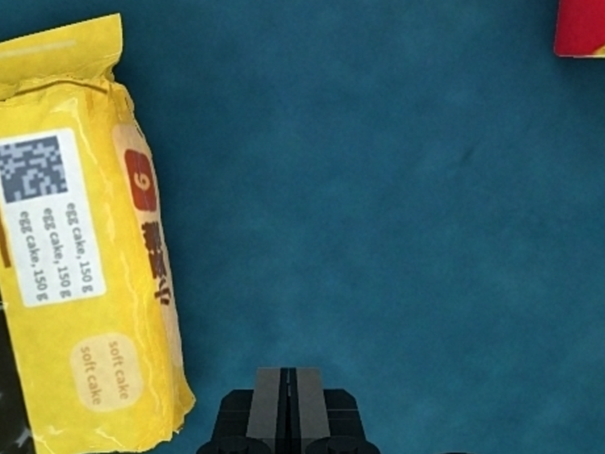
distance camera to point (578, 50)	0.250 meters
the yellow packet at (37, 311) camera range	0.230 meters
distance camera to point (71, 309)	0.231 meters
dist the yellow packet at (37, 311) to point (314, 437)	0.142 meters
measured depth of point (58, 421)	0.236 meters
